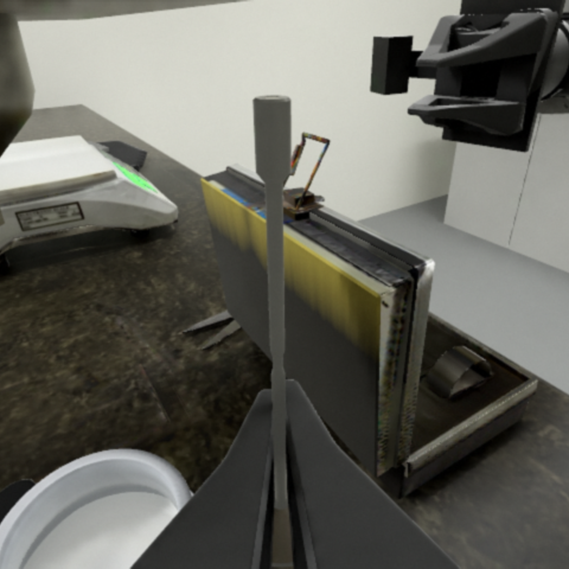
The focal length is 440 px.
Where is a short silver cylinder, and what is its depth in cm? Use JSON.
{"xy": [440, 371], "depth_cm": 32.0}
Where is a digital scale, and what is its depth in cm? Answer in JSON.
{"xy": [136, 202], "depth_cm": 61.2}
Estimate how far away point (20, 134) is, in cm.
135.8
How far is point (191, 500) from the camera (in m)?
0.068
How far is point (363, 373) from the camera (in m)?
0.222
